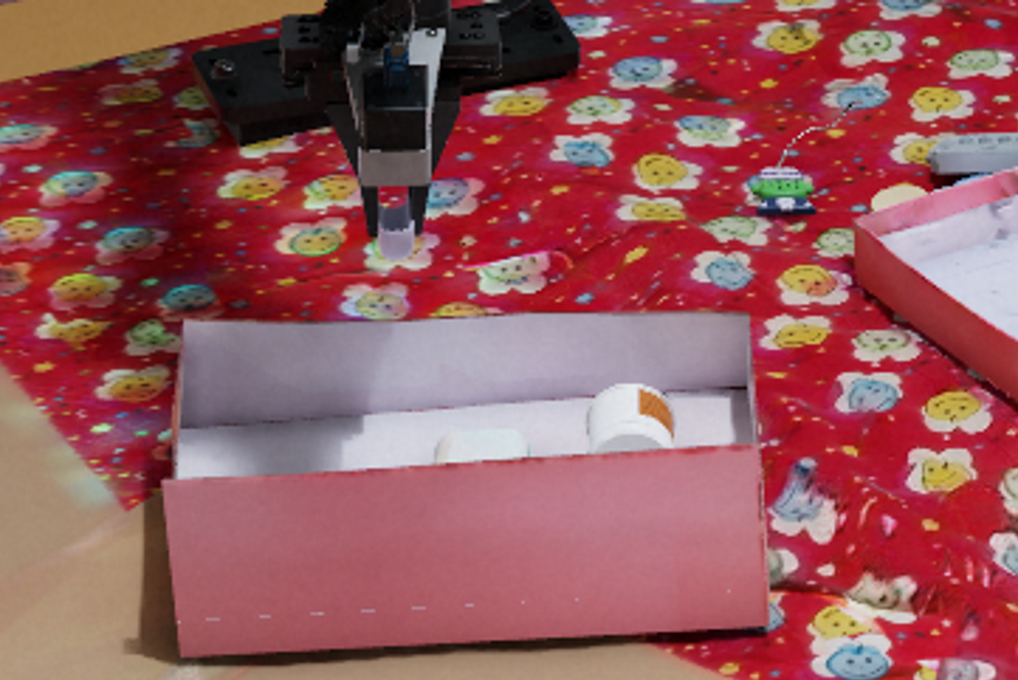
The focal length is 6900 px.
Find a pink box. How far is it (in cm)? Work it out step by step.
Position in the image: (390, 543)
Endpoints: (163, 489), (760, 458)
Apparent size = √((760 - 163)² + (489 - 458)²) = 598 px
Physical size ≈ 27.4 cm
Depth = focal length · physical size / apparent size = 6900 · 27.4 / 598 = 316.2 cm
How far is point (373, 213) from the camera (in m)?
3.253
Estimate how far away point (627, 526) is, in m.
3.162
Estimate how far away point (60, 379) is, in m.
3.425
